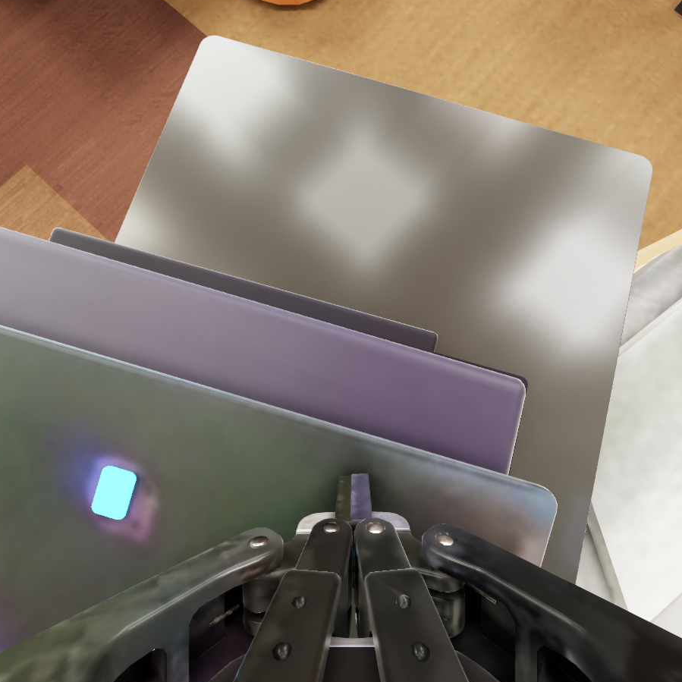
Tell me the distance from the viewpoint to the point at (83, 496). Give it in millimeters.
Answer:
135 mm.
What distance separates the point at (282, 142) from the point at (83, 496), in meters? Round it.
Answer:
I get 0.41 m.
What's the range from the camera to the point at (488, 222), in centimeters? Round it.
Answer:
Looks like 36 cm.
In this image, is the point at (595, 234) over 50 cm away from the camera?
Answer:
No.
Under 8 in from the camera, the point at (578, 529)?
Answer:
No.
